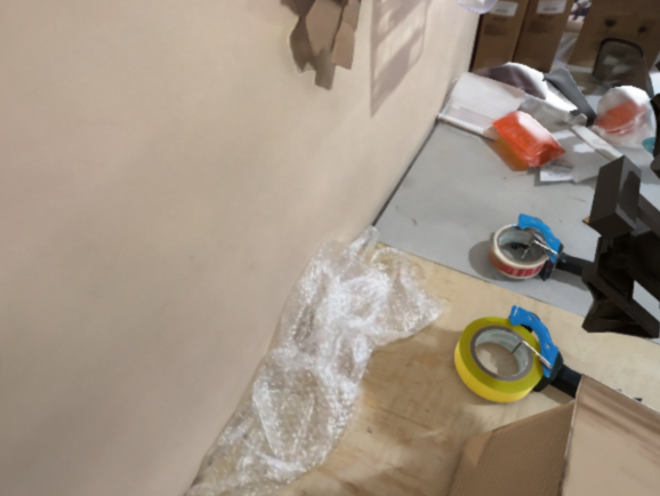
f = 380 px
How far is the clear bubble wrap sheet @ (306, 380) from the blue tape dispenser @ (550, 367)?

Roughly 14 inches.

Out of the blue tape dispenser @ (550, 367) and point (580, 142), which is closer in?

The blue tape dispenser @ (550, 367).

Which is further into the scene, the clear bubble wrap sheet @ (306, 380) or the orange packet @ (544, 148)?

The orange packet.

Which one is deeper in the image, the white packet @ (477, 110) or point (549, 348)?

The white packet @ (477, 110).

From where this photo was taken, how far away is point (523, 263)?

Roughly 28 inches.

